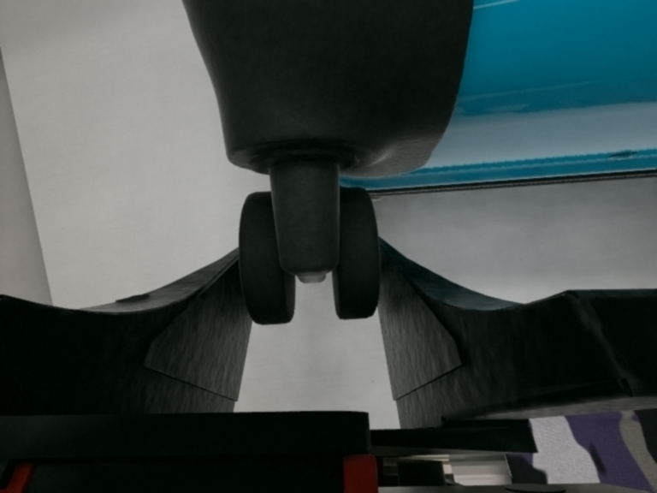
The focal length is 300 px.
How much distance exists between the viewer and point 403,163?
110 mm

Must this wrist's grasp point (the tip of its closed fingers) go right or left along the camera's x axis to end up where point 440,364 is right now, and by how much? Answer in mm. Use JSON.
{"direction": "right", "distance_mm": 32}

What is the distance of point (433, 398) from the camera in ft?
0.245

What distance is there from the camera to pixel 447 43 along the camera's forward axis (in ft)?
0.192

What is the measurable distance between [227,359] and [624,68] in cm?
12.8

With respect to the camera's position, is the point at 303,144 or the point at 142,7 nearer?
the point at 303,144

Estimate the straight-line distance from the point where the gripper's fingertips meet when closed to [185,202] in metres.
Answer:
0.230

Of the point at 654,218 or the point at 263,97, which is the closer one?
the point at 263,97

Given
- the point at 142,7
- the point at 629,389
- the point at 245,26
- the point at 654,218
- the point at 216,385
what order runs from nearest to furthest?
the point at 629,389, the point at 245,26, the point at 216,385, the point at 654,218, the point at 142,7

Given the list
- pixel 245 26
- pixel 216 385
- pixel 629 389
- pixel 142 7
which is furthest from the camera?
pixel 142 7

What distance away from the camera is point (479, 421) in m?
0.069

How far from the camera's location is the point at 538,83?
0.066 meters

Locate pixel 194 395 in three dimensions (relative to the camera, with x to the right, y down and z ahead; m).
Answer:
(-0.036, 0.040, 0.081)

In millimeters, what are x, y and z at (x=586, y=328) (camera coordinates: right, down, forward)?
(26, 8, 30)

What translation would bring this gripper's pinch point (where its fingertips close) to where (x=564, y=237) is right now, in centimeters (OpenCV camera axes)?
(20.9, -0.1, 11.7)

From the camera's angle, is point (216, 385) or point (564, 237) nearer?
point (216, 385)

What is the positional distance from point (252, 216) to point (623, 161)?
0.517 feet

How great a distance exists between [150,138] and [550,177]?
0.351 meters

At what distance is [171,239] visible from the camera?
321 millimetres

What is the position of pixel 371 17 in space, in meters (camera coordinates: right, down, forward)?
(0.008, -0.044, 0.057)

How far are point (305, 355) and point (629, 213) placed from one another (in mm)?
310

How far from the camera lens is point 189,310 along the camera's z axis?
2.92 inches

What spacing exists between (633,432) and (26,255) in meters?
0.631

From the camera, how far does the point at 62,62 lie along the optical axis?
32.7cm

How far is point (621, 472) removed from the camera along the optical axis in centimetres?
21.7

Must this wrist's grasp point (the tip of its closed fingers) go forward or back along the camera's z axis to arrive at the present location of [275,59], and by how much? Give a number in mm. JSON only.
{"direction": "back", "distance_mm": 75}

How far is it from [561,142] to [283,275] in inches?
4.00
